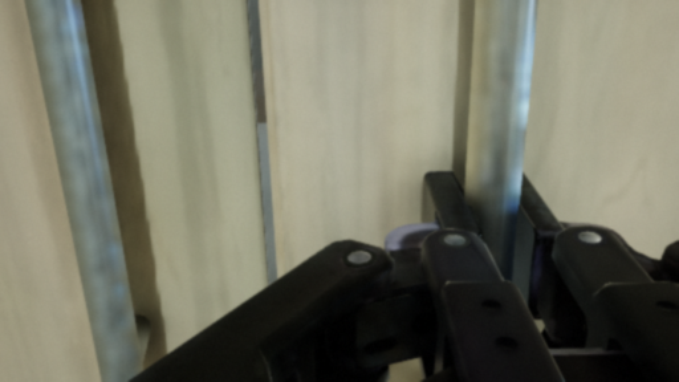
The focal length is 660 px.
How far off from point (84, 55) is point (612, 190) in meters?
0.143

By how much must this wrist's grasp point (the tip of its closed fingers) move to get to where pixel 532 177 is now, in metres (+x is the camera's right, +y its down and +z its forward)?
(0.018, -0.007, 0.008)

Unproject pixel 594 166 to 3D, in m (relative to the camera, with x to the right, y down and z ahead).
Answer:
(0.070, -0.007, 0.180)

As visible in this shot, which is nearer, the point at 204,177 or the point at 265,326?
the point at 265,326

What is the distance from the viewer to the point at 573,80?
16.9 centimetres

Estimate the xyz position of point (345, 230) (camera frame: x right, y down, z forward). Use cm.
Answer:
(0.2, 1.0, 17.0)

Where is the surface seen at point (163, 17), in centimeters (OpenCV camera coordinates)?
(-4.8, -4.8, 18.2)

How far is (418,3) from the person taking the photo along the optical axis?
0.152 m

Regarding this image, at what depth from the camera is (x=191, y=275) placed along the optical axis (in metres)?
0.214

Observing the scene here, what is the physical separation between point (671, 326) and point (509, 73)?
0.193ft

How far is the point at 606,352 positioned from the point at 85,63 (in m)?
0.128

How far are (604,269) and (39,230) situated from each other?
0.163 metres

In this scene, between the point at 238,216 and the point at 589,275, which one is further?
the point at 238,216

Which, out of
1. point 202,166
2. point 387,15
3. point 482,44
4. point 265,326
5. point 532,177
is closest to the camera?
point 265,326

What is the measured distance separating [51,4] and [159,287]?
0.324ft

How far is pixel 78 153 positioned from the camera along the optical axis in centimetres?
16.1

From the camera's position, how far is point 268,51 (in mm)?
152

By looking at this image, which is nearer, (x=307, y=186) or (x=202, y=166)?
(x=307, y=186)

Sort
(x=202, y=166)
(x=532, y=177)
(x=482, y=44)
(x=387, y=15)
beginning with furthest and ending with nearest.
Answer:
(x=202, y=166) → (x=532, y=177) → (x=387, y=15) → (x=482, y=44)

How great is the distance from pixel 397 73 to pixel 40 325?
0.470 ft

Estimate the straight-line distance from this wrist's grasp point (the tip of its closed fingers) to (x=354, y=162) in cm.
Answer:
3.2

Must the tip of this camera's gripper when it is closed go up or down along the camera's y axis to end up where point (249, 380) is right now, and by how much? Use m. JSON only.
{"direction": "down", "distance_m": 0.021}

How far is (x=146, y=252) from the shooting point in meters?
0.209

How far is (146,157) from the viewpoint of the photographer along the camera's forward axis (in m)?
0.197

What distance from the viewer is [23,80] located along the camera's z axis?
0.184 meters

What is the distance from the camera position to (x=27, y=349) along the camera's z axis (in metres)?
0.217

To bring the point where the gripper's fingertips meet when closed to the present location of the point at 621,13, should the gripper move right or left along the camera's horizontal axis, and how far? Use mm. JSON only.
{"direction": "right", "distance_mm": 37}
